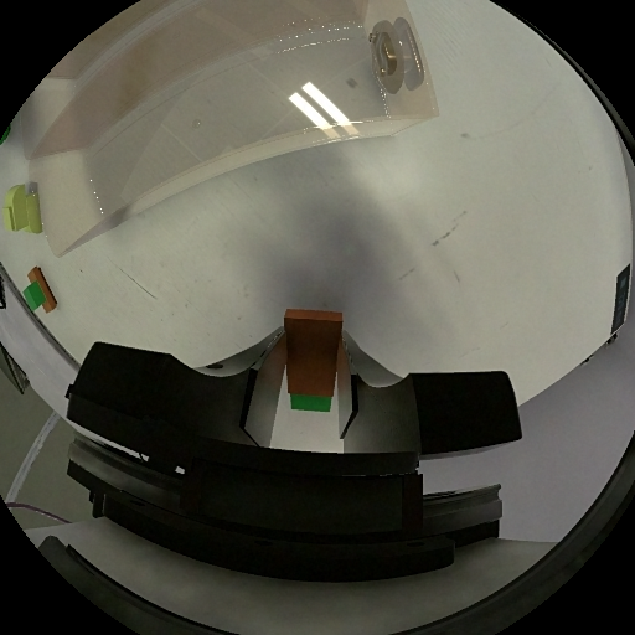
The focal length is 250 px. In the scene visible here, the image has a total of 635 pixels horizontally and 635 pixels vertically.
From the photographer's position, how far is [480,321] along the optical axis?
181 millimetres

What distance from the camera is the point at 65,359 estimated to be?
0.278 metres

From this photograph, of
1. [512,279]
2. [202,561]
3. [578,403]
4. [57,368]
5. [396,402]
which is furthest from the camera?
[57,368]

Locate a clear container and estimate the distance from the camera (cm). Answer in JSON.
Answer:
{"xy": [163, 92], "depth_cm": 9.4}

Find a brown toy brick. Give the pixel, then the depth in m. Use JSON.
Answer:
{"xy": [305, 331], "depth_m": 0.138}

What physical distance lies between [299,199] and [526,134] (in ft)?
0.551

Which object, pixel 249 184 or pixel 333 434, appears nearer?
pixel 249 184

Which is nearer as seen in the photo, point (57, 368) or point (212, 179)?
point (212, 179)

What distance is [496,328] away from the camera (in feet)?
0.602

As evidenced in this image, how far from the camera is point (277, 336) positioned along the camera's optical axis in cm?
12.3

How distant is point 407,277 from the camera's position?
166mm

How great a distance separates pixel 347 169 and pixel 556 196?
0.165 metres

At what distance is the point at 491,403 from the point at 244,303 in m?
0.179

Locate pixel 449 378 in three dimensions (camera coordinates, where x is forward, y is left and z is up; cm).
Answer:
(3.4, -2.0, -0.9)

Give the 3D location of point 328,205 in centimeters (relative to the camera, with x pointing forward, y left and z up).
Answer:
(14.3, -0.6, 6.9)

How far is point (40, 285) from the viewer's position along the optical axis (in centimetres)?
17.7

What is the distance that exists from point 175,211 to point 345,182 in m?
0.119

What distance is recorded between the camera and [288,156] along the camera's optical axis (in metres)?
0.127

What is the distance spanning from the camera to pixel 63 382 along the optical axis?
33.1cm

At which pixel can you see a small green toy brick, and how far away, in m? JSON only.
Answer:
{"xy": [37, 294], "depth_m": 0.173}
